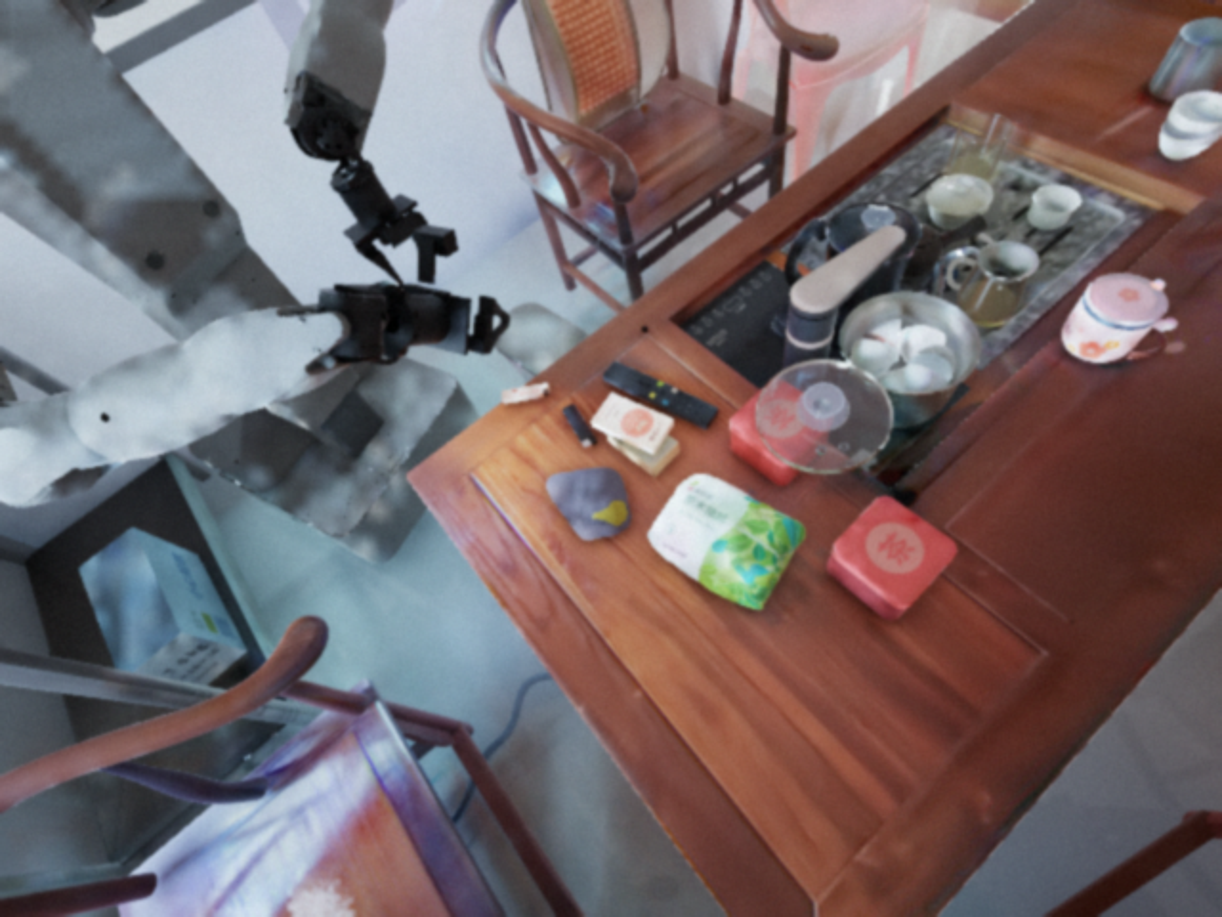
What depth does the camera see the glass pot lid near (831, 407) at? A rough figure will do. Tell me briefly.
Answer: 69 cm or so.
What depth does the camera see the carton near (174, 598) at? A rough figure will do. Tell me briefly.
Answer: 132 cm or so.
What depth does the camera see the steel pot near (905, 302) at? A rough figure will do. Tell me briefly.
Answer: 79 cm or so.
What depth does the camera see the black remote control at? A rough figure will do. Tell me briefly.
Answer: 83 cm or so.
